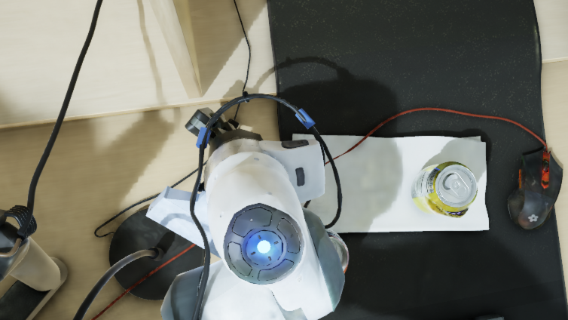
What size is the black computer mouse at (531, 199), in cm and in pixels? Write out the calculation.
Real span ≈ 12.2 cm
Edges: (522, 230), (547, 152)
Span in pixels = √((547 − 522)² + (230 − 152)²) = 82 px
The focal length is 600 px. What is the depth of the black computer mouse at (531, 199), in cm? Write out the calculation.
Distance from the camera = focal length × real span / span in pixels = 600 × 12.2 / 82 = 89.3 cm
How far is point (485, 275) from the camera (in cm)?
88.3
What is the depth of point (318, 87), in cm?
84.7
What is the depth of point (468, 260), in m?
0.881
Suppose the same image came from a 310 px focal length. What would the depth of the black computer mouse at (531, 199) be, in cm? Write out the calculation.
Distance from the camera = focal length × real span / span in pixels = 310 × 12.2 / 82 = 46.1 cm
